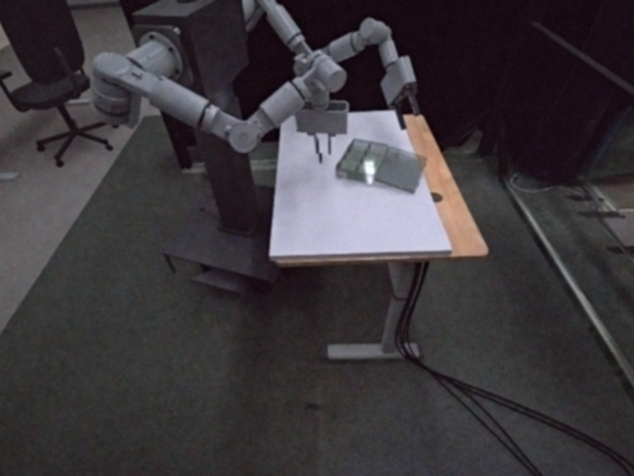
Along the viewing direction, how far away is the spot at (x=473, y=144), in feet? Answer in JSON.
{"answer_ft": 8.4}
Under 8.8 ft from the camera, the spot at (x=366, y=433)? Answer in JSON.
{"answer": true}
Where along the depth axis is the spot at (x=161, y=416), counting from the camera, in feet? Answer in JSON.
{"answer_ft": 4.4}
